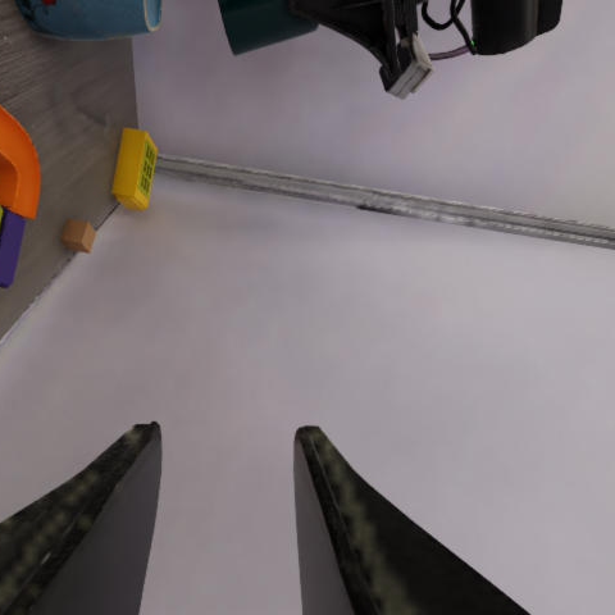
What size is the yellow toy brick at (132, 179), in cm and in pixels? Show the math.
True span ≈ 11.3 cm
Edges: (127, 208), (141, 130)
Apparent span = √((141 - 127)² + (208 - 130)²) = 79 px
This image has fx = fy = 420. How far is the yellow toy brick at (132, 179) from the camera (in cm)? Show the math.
Distance = focal length · true span / apparent span = 420 · 11.3 / 79 = 60.1 cm
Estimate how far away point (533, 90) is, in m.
0.630
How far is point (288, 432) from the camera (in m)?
0.394
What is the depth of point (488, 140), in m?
0.682
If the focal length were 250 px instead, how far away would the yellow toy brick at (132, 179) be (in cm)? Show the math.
Distance = focal length · true span / apparent span = 250 · 11.3 / 79 = 35.8 cm
